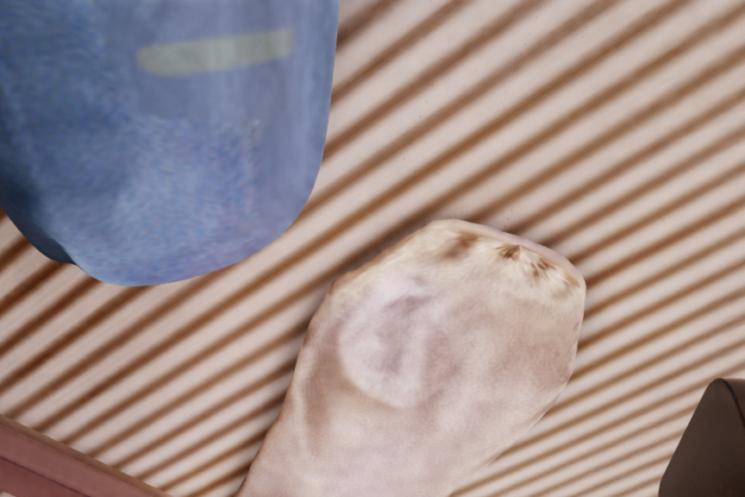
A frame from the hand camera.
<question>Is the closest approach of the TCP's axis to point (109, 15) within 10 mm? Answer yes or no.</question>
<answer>no</answer>
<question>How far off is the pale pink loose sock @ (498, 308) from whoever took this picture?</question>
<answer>Somewhere near 189 mm.</answer>
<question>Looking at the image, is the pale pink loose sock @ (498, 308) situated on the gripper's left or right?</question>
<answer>The pale pink loose sock @ (498, 308)? right.</answer>
